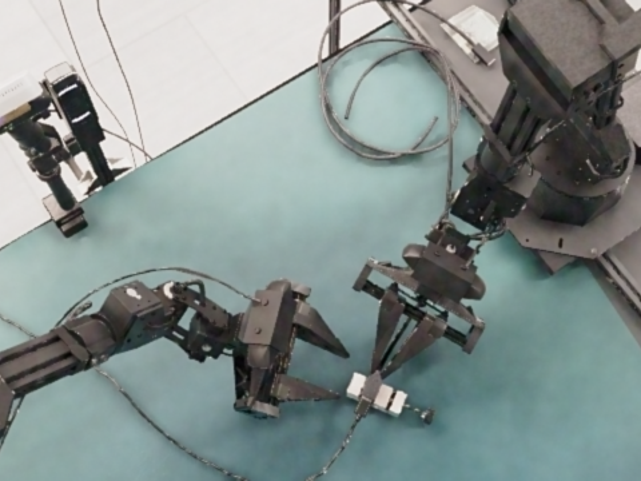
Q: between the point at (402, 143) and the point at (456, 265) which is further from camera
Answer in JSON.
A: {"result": "point at (402, 143)"}
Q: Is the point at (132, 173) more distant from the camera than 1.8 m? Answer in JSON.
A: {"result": false}
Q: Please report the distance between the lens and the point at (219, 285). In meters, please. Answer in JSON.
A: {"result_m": 1.169}
